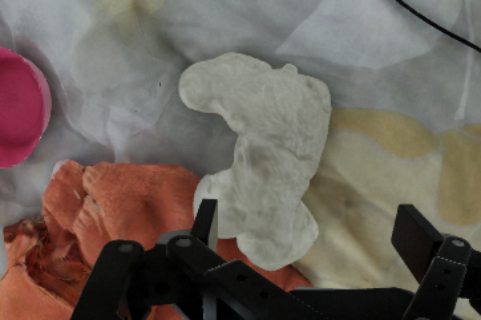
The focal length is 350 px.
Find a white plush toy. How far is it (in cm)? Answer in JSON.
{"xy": [292, 117], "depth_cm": 24.0}
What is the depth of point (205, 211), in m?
0.138
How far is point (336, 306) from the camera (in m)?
0.085
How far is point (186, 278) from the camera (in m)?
0.107
